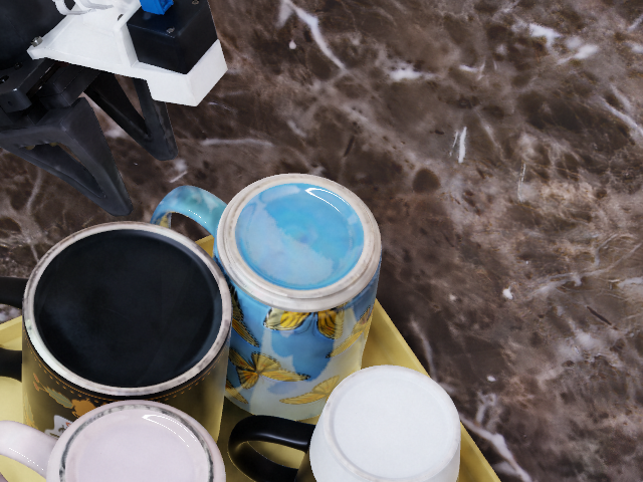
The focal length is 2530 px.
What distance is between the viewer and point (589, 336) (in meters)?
1.402

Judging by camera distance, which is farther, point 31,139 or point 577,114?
point 577,114

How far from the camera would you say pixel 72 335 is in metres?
1.241

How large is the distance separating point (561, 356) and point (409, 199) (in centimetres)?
13.0

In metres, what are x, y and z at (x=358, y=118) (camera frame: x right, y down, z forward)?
(0.021, -0.071, 1.472)

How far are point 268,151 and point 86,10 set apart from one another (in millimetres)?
247

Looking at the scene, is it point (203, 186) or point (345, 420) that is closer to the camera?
point (345, 420)

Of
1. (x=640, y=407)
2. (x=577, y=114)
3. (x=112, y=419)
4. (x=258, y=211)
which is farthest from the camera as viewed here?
(x=577, y=114)

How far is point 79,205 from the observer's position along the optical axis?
1420mm

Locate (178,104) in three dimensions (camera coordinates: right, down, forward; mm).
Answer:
(-83, -79, 1466)

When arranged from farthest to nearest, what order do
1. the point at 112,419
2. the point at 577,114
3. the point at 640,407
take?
the point at 577,114
the point at 640,407
the point at 112,419

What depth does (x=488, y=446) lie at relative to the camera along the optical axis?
1357 mm

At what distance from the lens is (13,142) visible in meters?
1.277

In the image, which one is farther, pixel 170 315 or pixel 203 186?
pixel 203 186

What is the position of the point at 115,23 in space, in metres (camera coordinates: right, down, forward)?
(-0.100, -0.105, 1.223)

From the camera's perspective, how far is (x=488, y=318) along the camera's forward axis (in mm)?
1402

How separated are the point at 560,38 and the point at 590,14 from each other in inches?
1.10

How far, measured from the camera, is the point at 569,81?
150.1cm

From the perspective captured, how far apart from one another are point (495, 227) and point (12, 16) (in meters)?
0.336

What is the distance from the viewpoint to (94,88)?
1316mm

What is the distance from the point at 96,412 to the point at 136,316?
0.062 m

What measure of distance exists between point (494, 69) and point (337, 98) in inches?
3.87

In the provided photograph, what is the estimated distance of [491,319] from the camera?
1.402 metres
